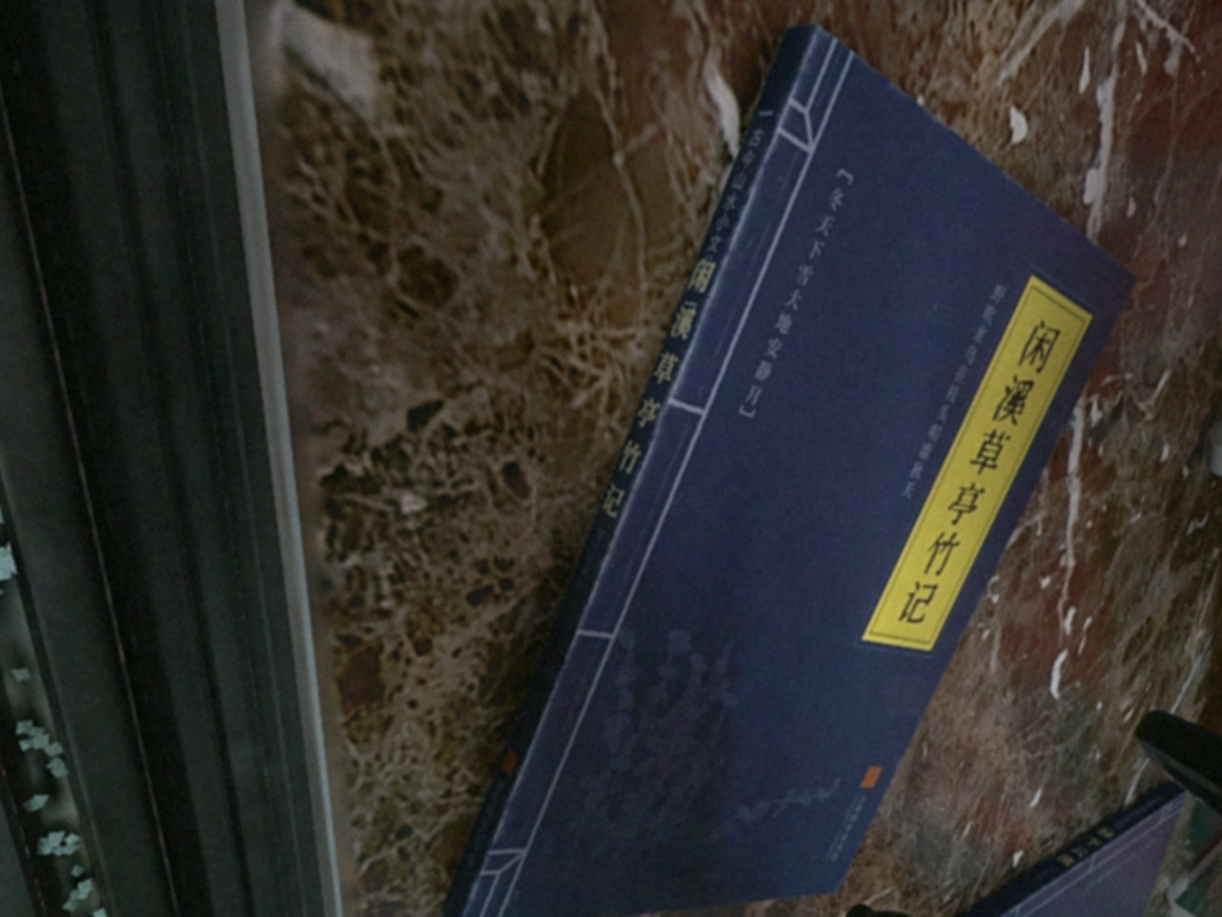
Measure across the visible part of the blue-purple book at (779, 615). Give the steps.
Actual size: about 18.3 cm
Edges: (663, 912), (966, 141)
Size in the image = sqrt((966 - 663)^2 + (912 - 141)^2) = 828 px
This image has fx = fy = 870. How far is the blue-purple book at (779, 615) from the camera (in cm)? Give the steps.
Depth = focal length * actual size / size in the image = 870 * 18.3 / 828 = 19.2 cm
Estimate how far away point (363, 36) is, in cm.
11.9
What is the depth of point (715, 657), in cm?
18.8
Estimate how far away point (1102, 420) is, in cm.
24.9
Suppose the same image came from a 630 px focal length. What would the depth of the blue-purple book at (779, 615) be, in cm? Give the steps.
Depth = focal length * actual size / size in the image = 630 * 18.3 / 828 = 13.9 cm
